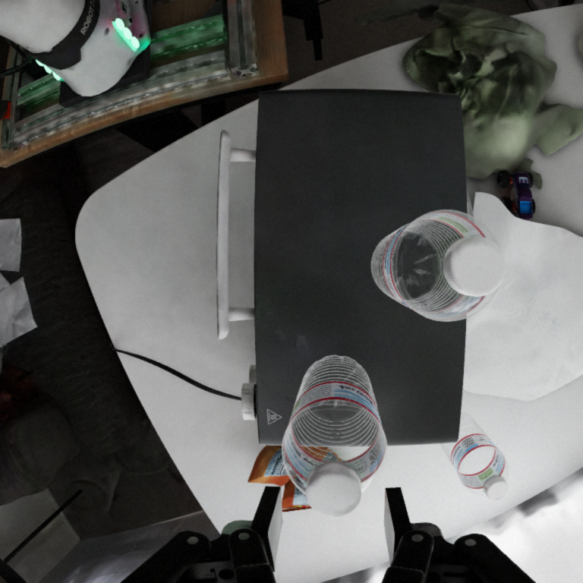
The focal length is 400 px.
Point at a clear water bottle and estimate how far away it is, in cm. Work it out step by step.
Location: (349, 411)
Endpoints: (288, 424), (382, 425)
Size in pixels = √((382 - 288)² + (425 - 424)²) = 94 px
True size ≈ 5.4 cm
Distance = focal length · true size / size in pixels = 400 · 5.4 / 94 = 23.0 cm
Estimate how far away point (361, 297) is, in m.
0.363
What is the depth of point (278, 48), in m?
0.547
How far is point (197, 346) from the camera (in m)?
0.575
